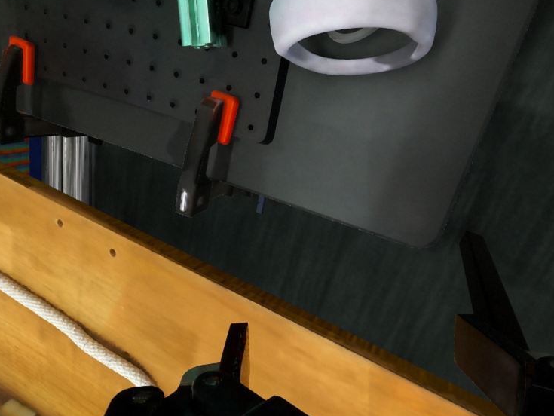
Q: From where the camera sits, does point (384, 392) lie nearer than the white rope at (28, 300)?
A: yes
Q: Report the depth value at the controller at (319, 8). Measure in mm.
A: 182 mm
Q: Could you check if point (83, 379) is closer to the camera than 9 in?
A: no
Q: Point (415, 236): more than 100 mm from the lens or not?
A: yes
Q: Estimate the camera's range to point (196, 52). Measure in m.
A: 0.294 m
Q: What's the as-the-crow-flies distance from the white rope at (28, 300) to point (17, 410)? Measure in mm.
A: 217 mm
